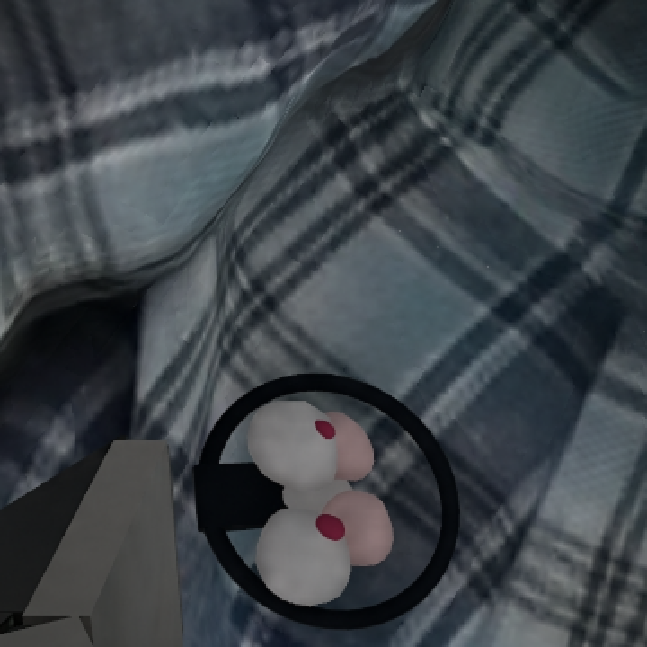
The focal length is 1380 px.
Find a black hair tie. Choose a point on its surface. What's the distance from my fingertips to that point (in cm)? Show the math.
Where the fingertips would meet: pixel (435, 524), depth ≈ 16.5 cm
Black hair tie: pixel (310, 558), depth ≈ 23.4 cm
Forward = object depth − fingertip depth = 23.4 − 16.5 = 6.9 cm
Right of the fingertips ≈ -2.2 cm
Down from the fingertips ≈ 1.6 cm
Total distance = √(forward² + right² + down²) = √(6.9² + (-2.2)² + 1.6²) = 7.4 cm
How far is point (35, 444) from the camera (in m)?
0.210
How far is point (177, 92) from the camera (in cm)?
18.6
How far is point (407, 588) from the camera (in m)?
0.243
